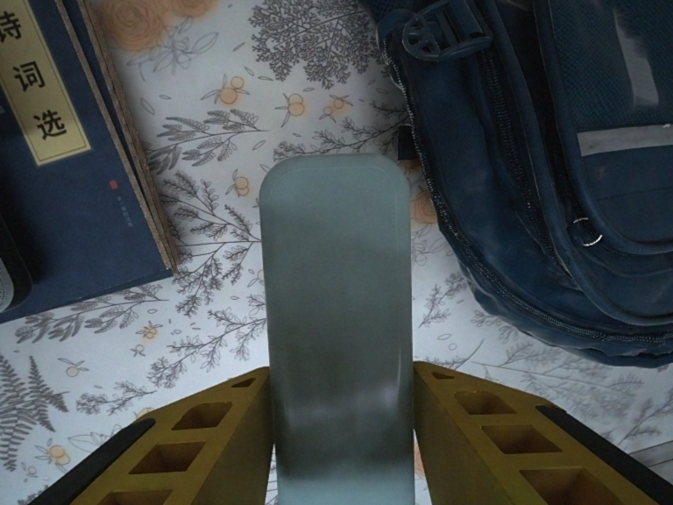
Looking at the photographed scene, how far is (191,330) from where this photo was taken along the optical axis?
20.2 centimetres

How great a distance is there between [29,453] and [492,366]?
1.224ft

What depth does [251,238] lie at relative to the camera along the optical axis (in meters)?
0.197

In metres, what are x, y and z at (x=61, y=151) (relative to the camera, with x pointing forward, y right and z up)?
(0.152, -0.158, 0.058)

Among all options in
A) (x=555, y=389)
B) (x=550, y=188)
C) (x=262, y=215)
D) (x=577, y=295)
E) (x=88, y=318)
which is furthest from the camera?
(x=555, y=389)

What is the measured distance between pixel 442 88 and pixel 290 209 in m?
0.119

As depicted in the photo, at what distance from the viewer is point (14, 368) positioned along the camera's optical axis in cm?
19.6

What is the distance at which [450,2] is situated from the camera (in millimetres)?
131

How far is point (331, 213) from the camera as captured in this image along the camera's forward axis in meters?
0.069

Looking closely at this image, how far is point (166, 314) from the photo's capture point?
199 millimetres

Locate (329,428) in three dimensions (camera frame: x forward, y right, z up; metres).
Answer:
(0.074, -0.002, -0.050)

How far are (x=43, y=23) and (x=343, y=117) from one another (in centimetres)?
17.5

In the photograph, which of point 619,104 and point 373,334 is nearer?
point 373,334

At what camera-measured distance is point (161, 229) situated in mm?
172

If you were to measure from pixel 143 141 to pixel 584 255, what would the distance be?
0.902ft

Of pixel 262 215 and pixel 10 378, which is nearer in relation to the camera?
pixel 262 215

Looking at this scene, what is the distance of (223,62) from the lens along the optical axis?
0.184 metres

